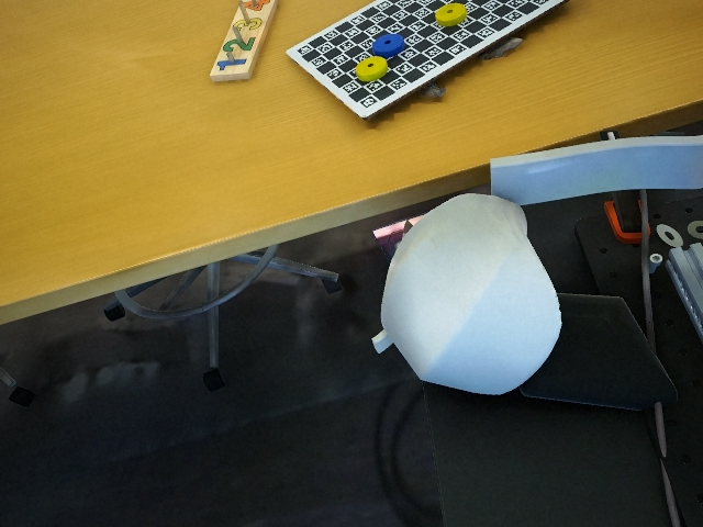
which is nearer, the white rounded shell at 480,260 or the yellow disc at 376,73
The white rounded shell
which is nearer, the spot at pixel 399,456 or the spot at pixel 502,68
The spot at pixel 502,68
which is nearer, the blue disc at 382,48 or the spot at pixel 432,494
The blue disc at 382,48
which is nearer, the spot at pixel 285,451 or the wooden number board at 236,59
The wooden number board at 236,59
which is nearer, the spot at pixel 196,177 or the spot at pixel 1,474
The spot at pixel 196,177
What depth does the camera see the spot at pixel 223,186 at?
72.9 cm
